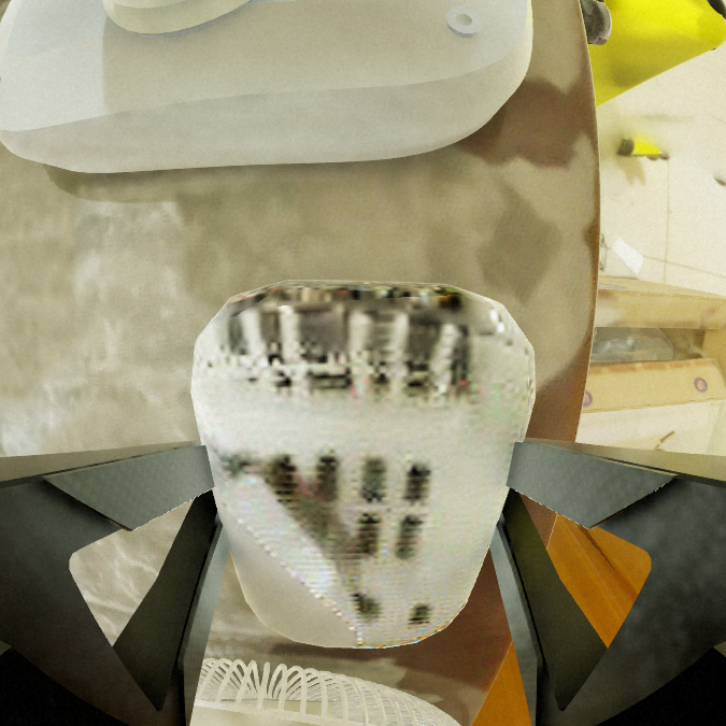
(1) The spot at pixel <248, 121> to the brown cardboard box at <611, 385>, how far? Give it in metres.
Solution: 0.597 meters
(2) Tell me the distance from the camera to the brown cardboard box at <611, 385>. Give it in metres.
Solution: 0.512 meters
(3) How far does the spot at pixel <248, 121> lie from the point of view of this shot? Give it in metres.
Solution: 0.068 meters
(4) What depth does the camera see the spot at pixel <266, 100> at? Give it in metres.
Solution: 0.063 meters
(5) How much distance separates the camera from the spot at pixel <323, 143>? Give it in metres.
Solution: 0.078 meters
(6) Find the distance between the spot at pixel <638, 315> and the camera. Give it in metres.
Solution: 0.494 meters
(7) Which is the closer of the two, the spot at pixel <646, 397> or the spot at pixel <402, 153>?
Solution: The spot at pixel <402, 153>
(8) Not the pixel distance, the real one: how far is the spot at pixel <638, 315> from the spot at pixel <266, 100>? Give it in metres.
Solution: 0.609 meters
